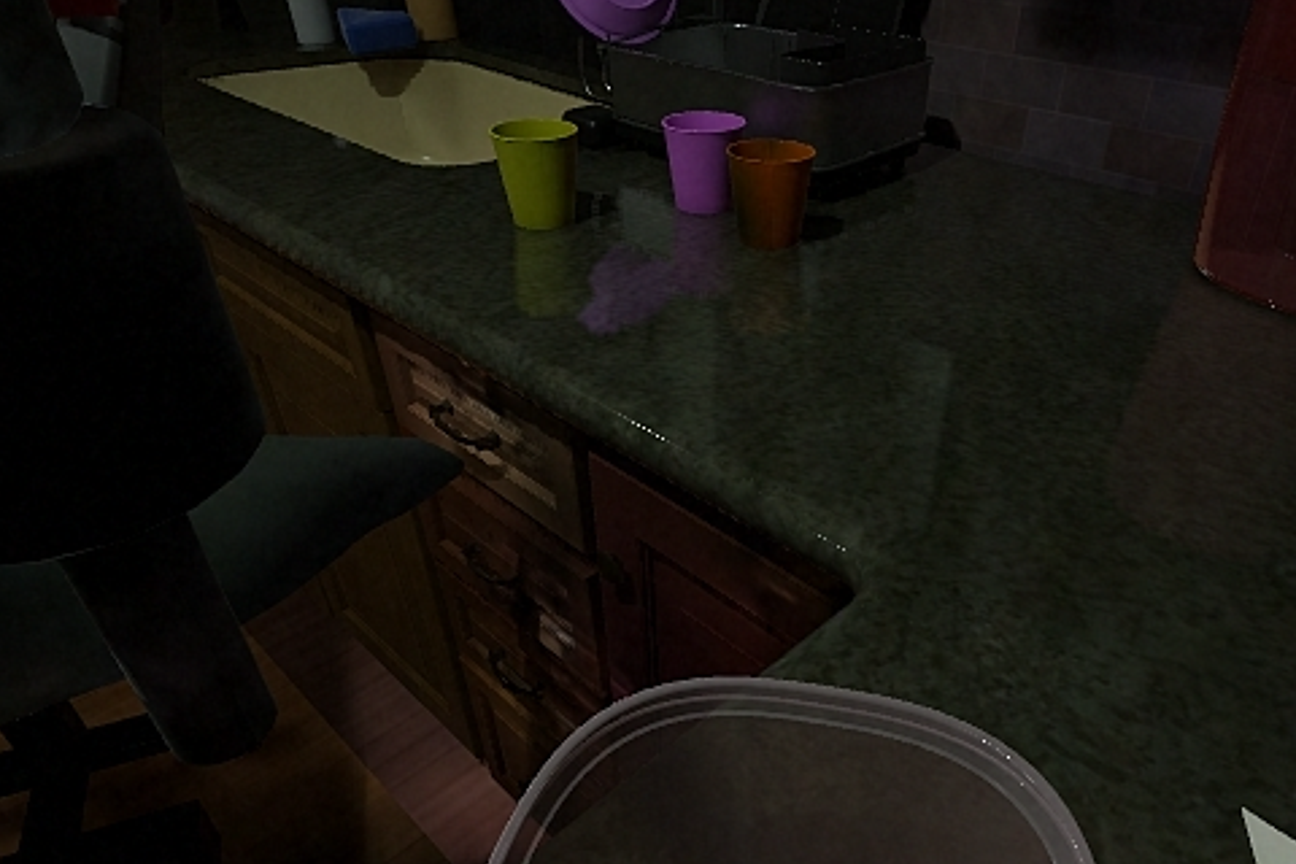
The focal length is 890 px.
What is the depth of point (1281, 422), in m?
0.604
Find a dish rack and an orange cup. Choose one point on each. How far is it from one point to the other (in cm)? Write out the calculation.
Dish rack: pixel (652, 82), depth ≈ 100.3 cm
Orange cup: pixel (765, 182), depth ≈ 79.6 cm
Difference across the image ≈ 23.0 cm
Depth difference = 100.3 - 79.6 = 20.7 cm
Distance = √(difference across the image² + depth difference²) = √(23.0² + 20.7²) = 30.9 cm
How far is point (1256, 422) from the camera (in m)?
0.603
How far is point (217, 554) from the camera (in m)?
0.572
